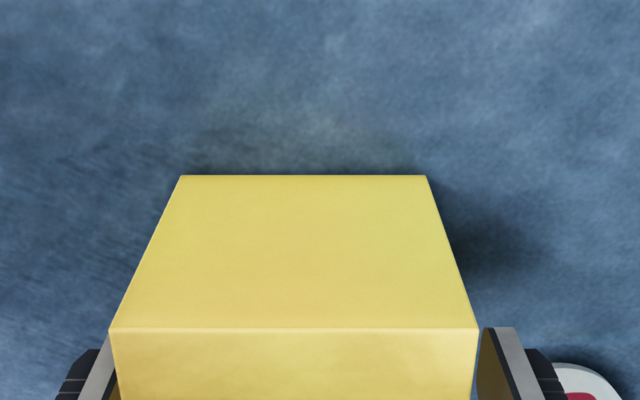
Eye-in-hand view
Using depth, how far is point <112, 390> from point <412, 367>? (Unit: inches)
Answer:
2.5in
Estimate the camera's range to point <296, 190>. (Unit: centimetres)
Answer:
17.2cm
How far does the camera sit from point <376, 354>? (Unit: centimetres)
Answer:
12.1cm
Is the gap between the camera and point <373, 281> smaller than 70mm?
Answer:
no
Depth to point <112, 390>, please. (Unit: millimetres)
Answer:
137mm
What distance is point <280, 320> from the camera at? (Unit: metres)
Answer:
0.121m
